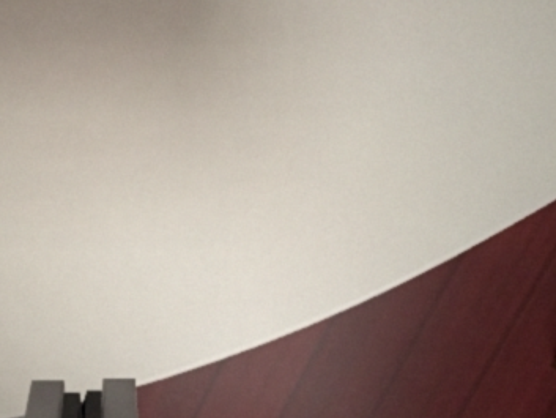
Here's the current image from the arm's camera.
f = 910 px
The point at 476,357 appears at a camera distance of 42.0 in.
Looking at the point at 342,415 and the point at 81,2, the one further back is the point at 342,415.
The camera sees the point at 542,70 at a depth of 8.9 in.
